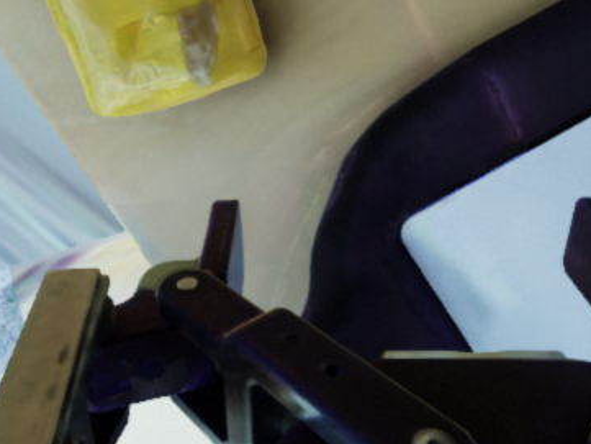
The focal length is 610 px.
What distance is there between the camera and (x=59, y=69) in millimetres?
284

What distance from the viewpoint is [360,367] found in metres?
0.086

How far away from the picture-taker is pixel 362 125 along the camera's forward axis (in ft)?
0.858

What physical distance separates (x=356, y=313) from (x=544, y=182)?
0.085m

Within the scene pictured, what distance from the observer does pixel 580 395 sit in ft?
0.296

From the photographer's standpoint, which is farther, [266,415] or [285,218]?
[285,218]

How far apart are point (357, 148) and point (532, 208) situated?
7.0 centimetres

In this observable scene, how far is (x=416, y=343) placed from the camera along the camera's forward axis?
0.785 ft

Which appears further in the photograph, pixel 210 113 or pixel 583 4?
pixel 210 113

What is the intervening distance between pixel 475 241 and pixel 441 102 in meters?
0.056

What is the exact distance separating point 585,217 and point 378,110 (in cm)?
12.1

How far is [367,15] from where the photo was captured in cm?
24.8

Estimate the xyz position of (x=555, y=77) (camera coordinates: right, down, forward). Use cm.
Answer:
(9.2, -5.1, 21.8)

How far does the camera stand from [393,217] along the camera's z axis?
0.241 metres

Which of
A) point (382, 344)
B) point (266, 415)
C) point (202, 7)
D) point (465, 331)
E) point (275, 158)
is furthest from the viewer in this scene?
point (275, 158)

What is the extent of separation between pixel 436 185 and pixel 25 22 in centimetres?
20.1

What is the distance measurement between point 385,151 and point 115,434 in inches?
6.17

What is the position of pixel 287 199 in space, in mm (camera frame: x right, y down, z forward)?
(-4, -11, 279)

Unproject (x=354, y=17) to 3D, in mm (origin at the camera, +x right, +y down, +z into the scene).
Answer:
(24, -84, 249)

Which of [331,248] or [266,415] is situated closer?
[266,415]

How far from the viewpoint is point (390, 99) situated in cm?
25.6

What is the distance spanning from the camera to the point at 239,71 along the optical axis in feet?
0.754

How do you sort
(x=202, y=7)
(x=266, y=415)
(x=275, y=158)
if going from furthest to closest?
1. (x=275, y=158)
2. (x=202, y=7)
3. (x=266, y=415)
